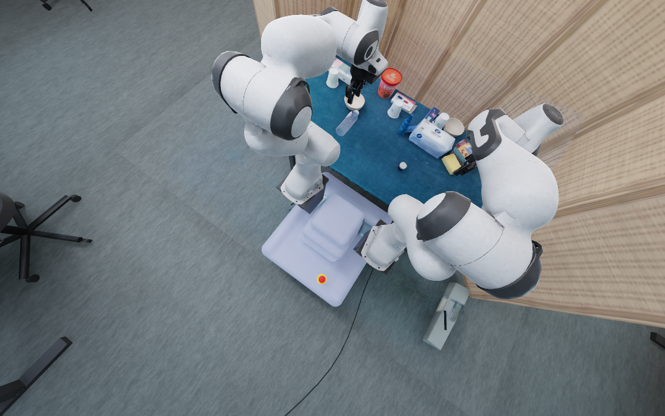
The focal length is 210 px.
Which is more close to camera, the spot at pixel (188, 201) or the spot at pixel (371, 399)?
the spot at pixel (371, 399)
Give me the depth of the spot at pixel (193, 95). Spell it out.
seven feet
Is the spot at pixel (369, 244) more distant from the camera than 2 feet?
yes
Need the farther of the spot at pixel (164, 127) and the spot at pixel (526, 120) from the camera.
the spot at pixel (164, 127)
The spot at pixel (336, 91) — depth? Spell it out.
four feet
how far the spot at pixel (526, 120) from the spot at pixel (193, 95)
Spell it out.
eight feet
